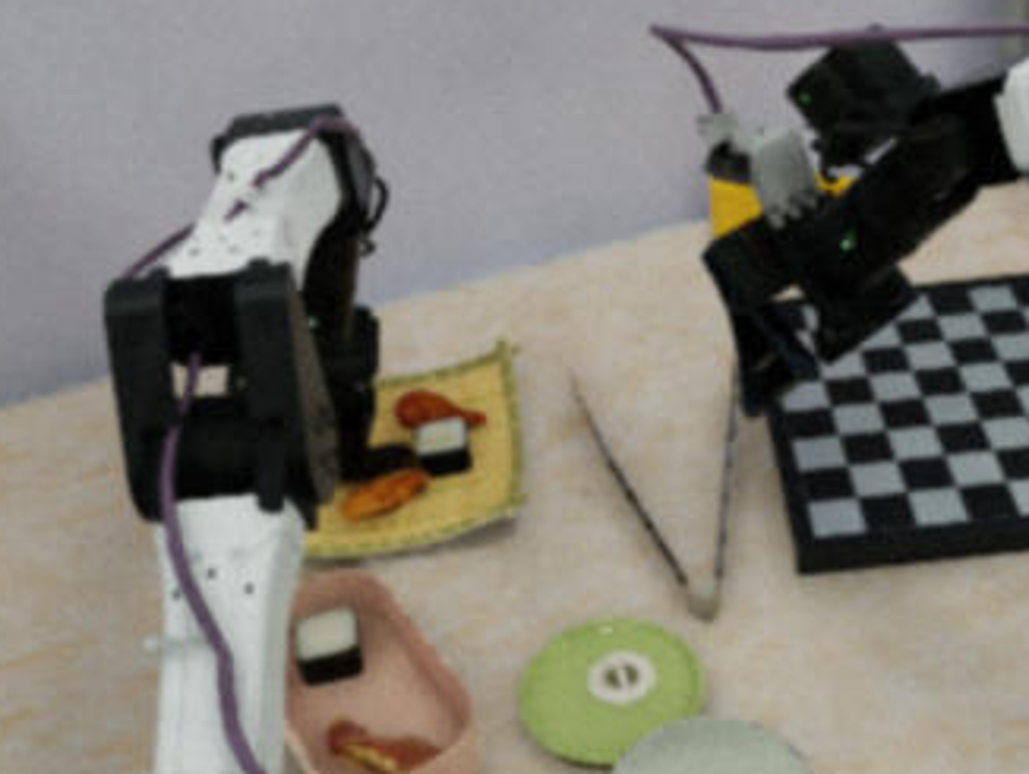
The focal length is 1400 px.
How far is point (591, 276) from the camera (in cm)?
131.6
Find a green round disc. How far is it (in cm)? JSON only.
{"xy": [585, 687], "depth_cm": 88.7}
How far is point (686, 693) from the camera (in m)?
0.875
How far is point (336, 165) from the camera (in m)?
0.875
